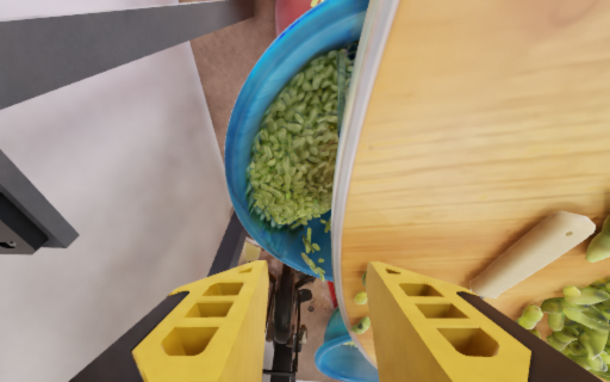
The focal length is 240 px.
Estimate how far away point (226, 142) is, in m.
0.269
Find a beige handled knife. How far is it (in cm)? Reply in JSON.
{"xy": [517, 269], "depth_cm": 15.3}
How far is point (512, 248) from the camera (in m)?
0.153
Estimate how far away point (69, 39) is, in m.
0.189
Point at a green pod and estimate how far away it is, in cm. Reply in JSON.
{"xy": [597, 248], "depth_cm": 14.5}
